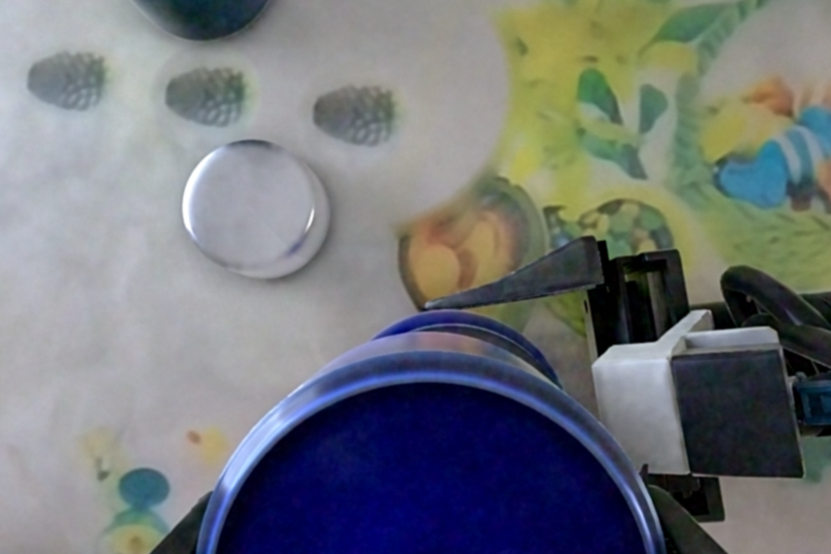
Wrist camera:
fingertip-to-silver bottle cap lateral offset - left 76 millimetres
forward distance from the gripper tips along the approach axis to the silver bottle cap - 190 millimetres
